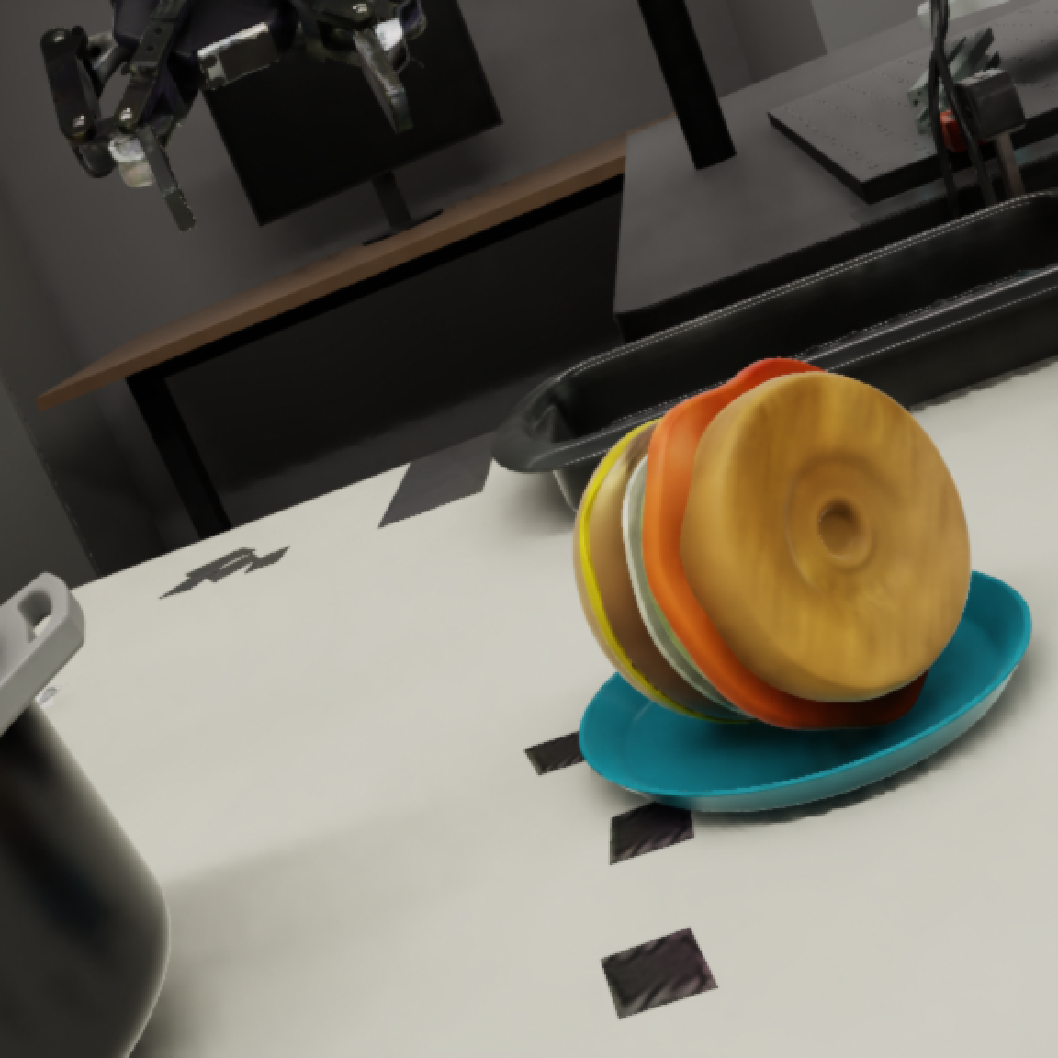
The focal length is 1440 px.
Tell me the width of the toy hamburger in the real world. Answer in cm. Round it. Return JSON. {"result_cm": 8}
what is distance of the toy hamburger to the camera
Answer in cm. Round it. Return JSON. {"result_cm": 28}
